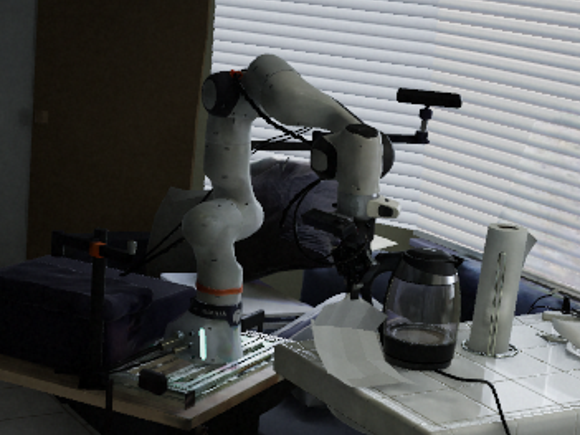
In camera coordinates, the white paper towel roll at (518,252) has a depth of 2.96 m.
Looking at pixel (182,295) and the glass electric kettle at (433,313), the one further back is pixel (182,295).
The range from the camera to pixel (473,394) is 2.75 m.
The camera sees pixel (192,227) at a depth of 3.18 m.
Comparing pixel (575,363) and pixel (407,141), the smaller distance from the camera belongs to pixel (575,363).
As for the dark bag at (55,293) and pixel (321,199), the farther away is pixel (321,199).
